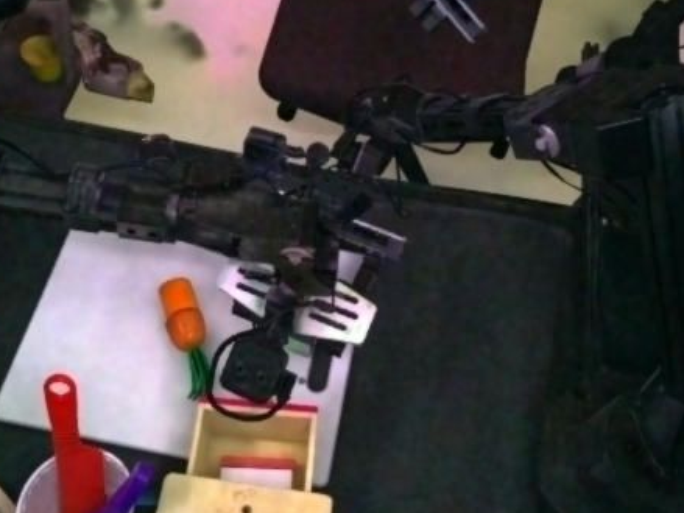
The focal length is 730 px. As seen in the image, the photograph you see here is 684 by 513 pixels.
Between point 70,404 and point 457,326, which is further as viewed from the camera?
point 457,326

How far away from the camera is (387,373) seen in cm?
82.6

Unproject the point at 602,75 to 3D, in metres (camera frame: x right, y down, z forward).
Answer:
(0.198, -0.138, 0.558)

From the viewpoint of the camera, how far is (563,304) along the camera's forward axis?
34.82 inches

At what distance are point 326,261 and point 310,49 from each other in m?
0.766

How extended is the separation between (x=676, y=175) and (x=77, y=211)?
0.436 metres

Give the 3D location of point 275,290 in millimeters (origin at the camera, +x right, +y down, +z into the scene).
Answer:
(-59, 30, 640)

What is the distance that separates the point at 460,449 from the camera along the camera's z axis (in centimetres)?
79.0

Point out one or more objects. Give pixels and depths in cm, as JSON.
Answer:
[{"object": "orange toy carrot", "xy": [187, 323], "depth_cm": 78.7}, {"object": "red utensil", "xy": [75, 473], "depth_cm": 65.9}, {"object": "red block", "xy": [267, 465], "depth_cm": 73.0}]

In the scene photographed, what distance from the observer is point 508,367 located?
2.755ft

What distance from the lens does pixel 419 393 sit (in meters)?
0.817

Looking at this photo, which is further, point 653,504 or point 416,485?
point 416,485

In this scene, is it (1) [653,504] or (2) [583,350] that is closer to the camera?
(1) [653,504]

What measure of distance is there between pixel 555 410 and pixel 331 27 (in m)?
0.825

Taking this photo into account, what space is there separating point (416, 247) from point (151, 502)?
16.48 inches

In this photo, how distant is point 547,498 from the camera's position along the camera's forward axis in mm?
732

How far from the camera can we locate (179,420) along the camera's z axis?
778 millimetres

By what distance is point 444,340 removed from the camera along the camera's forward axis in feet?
2.789
